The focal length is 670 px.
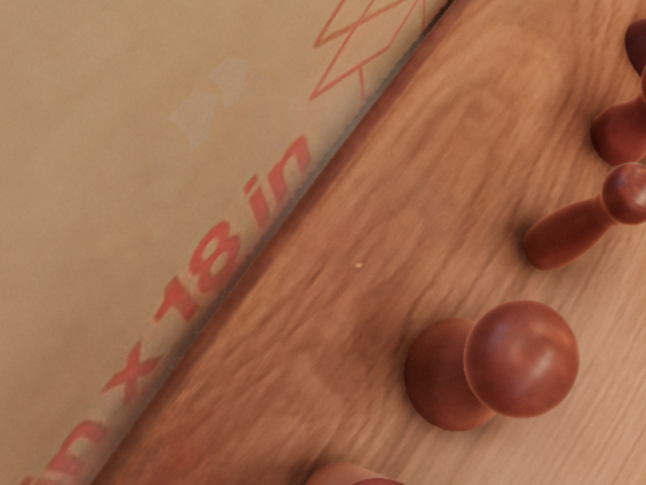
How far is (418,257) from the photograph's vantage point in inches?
9.24

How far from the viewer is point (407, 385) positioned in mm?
219

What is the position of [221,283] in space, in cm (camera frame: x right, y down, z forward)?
(-3.7, 1.5, 24.3)

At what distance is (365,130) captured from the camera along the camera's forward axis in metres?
0.248

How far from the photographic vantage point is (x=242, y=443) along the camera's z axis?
0.211 m

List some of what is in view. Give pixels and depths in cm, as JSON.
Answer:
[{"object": "dark red large pawn", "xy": [529, 351], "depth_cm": 15.5}]

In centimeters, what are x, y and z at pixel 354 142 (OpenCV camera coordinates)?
(1.2, -3.7, 24.7)

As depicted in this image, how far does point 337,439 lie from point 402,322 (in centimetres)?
4.6

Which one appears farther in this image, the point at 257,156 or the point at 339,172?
the point at 339,172

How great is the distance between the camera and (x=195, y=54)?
15.7cm

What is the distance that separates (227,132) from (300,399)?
0.090m

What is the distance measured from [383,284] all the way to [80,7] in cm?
14.5

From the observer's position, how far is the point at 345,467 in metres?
0.191

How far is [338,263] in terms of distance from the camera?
0.757 ft

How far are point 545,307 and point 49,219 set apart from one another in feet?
0.399

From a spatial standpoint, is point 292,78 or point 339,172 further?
point 339,172

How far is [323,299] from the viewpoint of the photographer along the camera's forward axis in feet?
0.744
